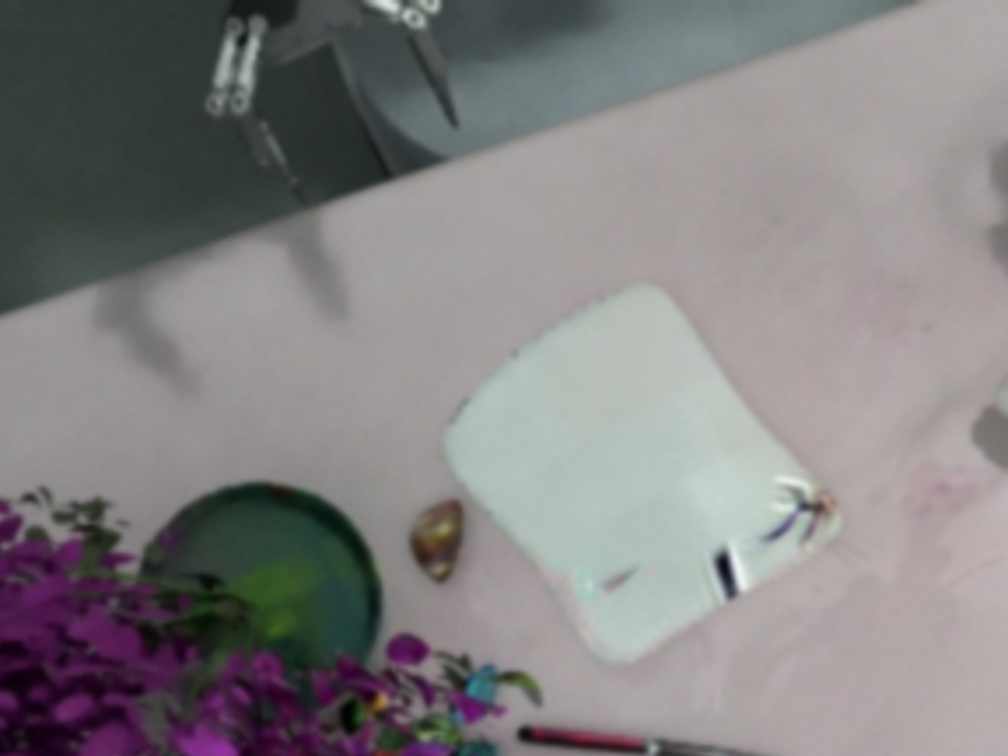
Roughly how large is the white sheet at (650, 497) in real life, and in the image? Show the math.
Real size ≈ 24.4 cm
Endpoints: (528, 340), (729, 598)
Apparent size = √((729 - 528)² + (598 - 340)²) = 327 px
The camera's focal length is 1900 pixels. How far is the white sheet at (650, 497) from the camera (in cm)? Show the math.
Depth = focal length · real size / apparent size = 1900 · 24.4 / 327 = 141.8 cm
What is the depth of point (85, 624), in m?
1.092
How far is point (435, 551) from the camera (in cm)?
139.5
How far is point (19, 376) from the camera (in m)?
1.413
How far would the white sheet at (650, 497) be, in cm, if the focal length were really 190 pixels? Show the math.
Depth = focal length · real size / apparent size = 190 · 24.4 / 327 = 14.2 cm
